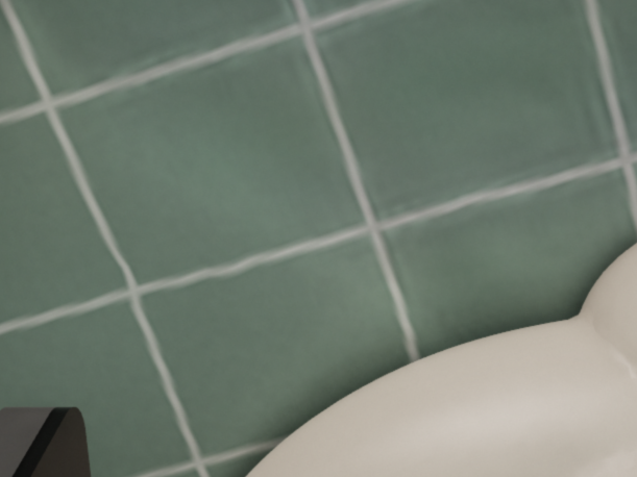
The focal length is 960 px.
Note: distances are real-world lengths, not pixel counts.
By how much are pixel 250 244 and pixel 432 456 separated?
0.05 meters

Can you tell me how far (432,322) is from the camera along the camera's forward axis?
18.3cm

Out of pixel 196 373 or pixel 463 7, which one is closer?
pixel 463 7

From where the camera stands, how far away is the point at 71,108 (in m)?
0.17

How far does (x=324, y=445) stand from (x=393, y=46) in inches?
2.82

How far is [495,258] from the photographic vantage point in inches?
6.98

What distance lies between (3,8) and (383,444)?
0.10 metres

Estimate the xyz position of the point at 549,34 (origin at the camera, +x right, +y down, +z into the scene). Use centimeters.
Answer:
(3.9, -3.5, 16.1)

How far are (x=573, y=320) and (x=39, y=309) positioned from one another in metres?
0.10

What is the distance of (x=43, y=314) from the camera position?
18.6cm

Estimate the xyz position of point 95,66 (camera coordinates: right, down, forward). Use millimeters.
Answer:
(-39, -30, 168)

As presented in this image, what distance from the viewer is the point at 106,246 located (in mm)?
181

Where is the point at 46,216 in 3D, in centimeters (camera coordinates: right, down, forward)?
(-5.0, -0.4, 17.9)

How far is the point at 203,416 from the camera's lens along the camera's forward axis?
0.633 feet

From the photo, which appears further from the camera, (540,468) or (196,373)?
(196,373)

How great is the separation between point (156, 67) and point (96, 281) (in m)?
0.04

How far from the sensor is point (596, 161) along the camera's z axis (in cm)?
16.9

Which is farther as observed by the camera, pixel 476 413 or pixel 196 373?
pixel 196 373

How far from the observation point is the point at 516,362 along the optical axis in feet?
0.55

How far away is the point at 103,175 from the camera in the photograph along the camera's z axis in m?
0.18
